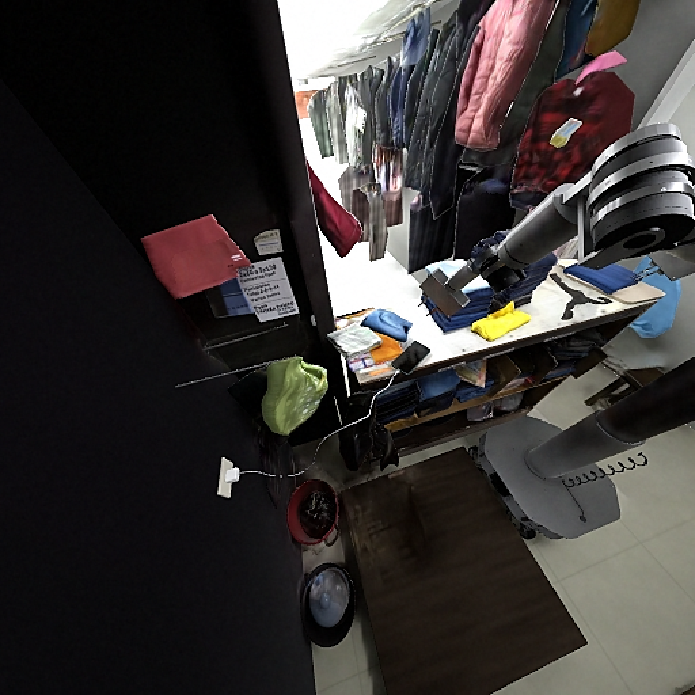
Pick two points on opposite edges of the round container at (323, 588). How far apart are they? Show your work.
Physical size ≈ 19.9 cm
Edge pixels: (309, 597), (348, 597)
Size in pixels = 348 − 309 = 39 px
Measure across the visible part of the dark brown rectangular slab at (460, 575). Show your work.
Physical size ≈ 93.5 cm
Edge pixels: (368, 610), (529, 550)
Size in pixels = √((529 − 368)² + (610 − 550)²) = 172 px
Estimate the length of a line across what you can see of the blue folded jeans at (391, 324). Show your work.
Physical size ≈ 18.4 cm
Edge pixels: (368, 315), (408, 331)
Size in pixels = √((408 − 368)² + (331 − 315)²) = 43 px
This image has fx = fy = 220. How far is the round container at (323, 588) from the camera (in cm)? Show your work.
Distance = focal length × physical size ÷ size in pixels = 220 × 19.9 ÷ 39 = 112.3 cm
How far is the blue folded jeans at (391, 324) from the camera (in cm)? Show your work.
Distance = focal length × physical size ÷ size in pixels = 220 × 18.4 ÷ 43 = 94.1 cm
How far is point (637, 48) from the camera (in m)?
1.009
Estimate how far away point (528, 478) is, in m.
1.258
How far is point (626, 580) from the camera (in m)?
1.217
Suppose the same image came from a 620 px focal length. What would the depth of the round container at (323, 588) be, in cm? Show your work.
Distance = focal length × physical size ÷ size in pixels = 620 × 19.9 ÷ 39 = 316.4 cm
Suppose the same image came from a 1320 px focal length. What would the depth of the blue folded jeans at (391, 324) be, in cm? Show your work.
Distance = focal length × physical size ÷ size in pixels = 1320 × 18.4 ÷ 43 = 564.8 cm
